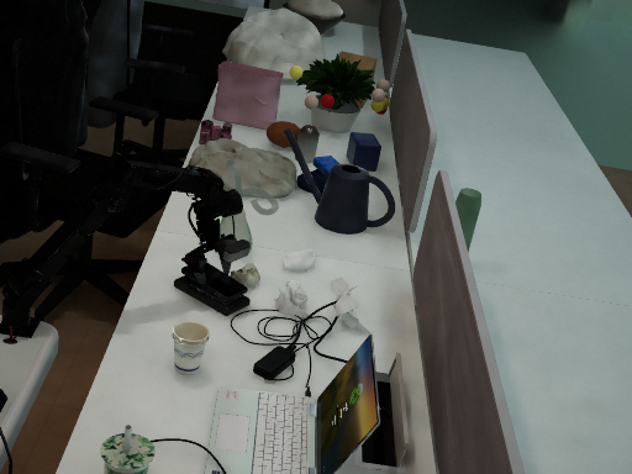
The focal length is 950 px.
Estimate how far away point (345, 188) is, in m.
2.75
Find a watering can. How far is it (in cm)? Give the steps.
Pixel: (342, 180)
Opposite edges: (314, 217), (343, 164)
Size in the image = sqrt((343 - 314)^2 + (217 - 164)^2) = 60 px
Physical size: about 18.3 cm
Depth = focal length * physical size / size in the image = 950 * 18.3 / 60 = 289.8 cm
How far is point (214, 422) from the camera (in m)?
1.90
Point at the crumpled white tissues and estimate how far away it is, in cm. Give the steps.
Pixel: (340, 286)
Opposite edges: (335, 311), (359, 304)
Size in the image = sqrt((359 - 335)^2 + (311 - 304)^2) = 25 px
Physical size: about 5.9 cm
Depth = focal length * physical size / size in the image = 950 * 5.9 / 25 = 224.2 cm
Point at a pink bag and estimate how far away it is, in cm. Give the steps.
Pixel: (253, 101)
Opposite edges: (217, 89), (278, 102)
Size in the image = sqrt((278 - 217)^2 + (102 - 89)^2) = 62 px
Physical size: about 22.7 cm
Depth = focal length * physical size / size in the image = 950 * 22.7 / 62 = 347.8 cm
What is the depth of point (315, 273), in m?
2.55
